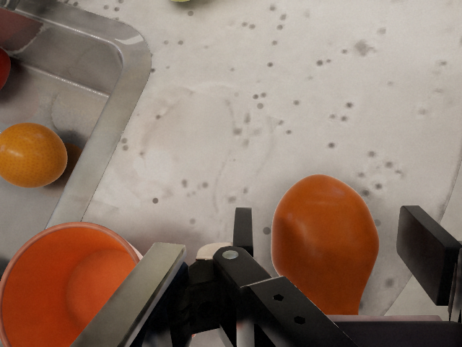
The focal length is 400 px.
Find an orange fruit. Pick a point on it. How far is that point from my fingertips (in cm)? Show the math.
Where the fingertips would meet: pixel (322, 219), depth ~ 16.8 cm
Orange fruit: pixel (21, 161), depth ~ 23.7 cm
Forward = object depth - fingertip depth = 23.7 - 16.8 = 6.9 cm
Right of the fingertips ~ -16.4 cm
Down from the fingertips ~ -2.6 cm
Total distance = sqrt(forward**2 + right**2 + down**2) = sqrt(6.9**2 + (-16.4)**2 + (-2.6)**2) = 18.0 cm
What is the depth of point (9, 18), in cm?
23.7
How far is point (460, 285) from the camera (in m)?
0.104
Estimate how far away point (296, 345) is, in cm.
7.7
